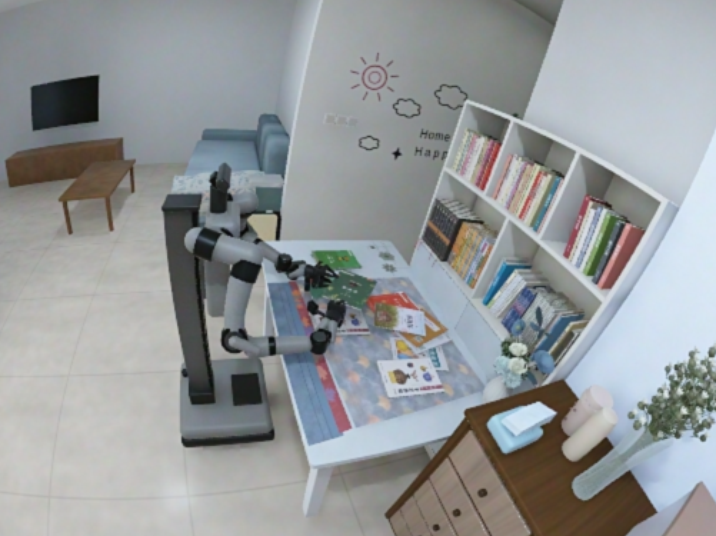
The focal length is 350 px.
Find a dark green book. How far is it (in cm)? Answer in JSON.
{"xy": [340, 289], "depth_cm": 141.6}
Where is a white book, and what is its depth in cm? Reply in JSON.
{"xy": [409, 380], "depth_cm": 127.3}
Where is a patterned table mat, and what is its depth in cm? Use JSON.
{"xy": [360, 372], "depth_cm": 126.5}
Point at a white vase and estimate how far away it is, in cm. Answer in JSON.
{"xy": [495, 389], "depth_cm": 121.5}
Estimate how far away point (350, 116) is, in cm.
233.7
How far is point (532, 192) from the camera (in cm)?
117.3
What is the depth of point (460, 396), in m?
1.285
